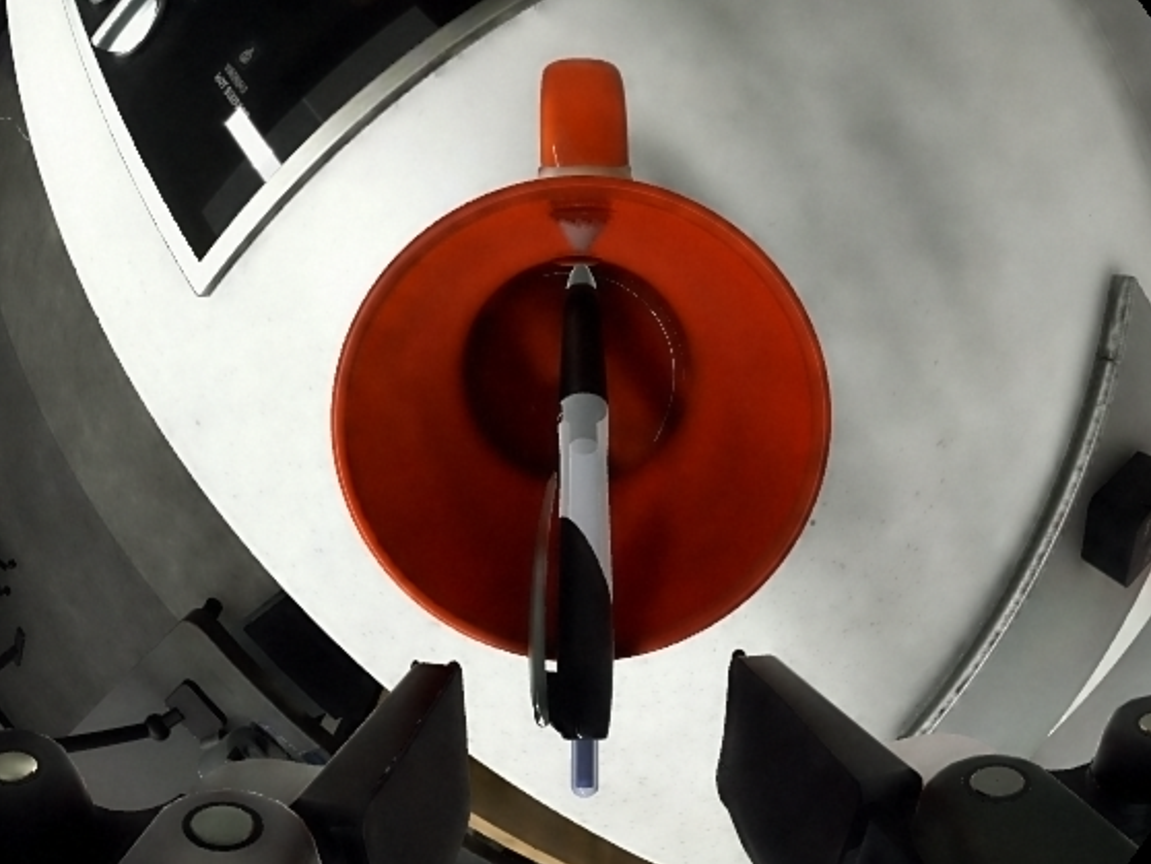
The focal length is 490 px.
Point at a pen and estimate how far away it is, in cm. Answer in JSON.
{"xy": [584, 524], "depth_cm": 8.9}
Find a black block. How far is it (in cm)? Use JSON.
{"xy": [1102, 543], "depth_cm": 14.8}
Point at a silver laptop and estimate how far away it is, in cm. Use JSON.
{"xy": [984, 693], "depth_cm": 18.8}
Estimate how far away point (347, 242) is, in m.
0.157
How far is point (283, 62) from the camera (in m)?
0.132
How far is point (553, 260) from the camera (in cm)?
14.5
